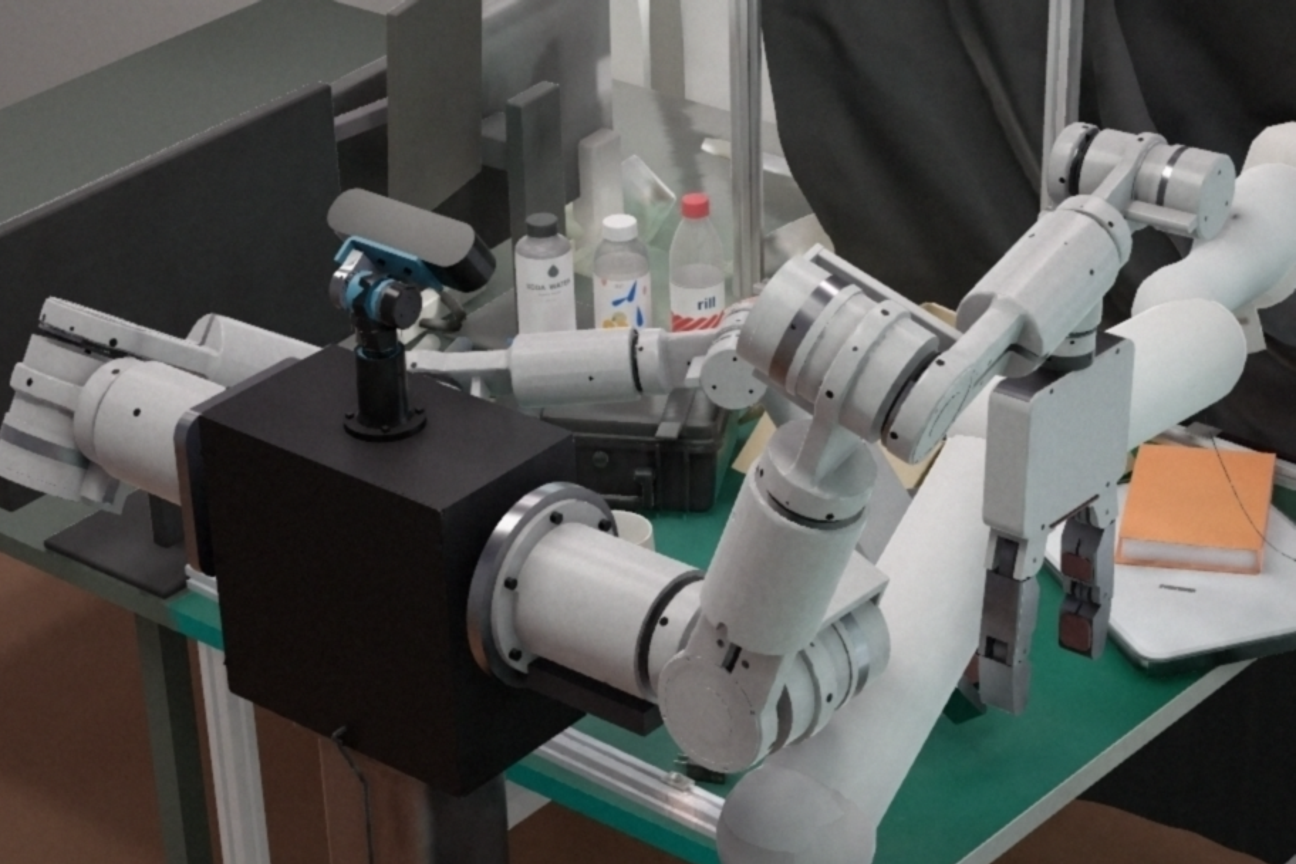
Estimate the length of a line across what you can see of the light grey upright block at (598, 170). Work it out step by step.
Actual size ≈ 13.5 cm
Edges: (598, 130), (598, 234)
Apparent size = 234 − 130 = 104 px
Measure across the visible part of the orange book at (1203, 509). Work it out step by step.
Actual size ≈ 15.6 cm
Edges: (1125, 503), (1268, 514)
Apparent size = √((1268 − 1125)² + (514 − 503)²) = 143 px
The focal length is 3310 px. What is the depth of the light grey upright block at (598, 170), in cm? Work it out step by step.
Distance from the camera = focal length × actual size / apparent size = 3310 × 13.5 / 104 = 429.7 cm
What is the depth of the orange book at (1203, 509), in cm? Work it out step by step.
Distance from the camera = focal length × actual size / apparent size = 3310 × 15.6 / 143 = 361.1 cm
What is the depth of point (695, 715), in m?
2.562
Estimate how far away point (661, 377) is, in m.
3.203
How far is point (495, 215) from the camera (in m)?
4.171
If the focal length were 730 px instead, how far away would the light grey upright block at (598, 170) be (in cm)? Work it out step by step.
Distance from the camera = focal length × actual size / apparent size = 730 × 13.5 / 104 = 94.8 cm
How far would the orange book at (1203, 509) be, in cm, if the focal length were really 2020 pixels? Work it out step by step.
Distance from the camera = focal length × actual size / apparent size = 2020 × 15.6 / 143 = 220.4 cm
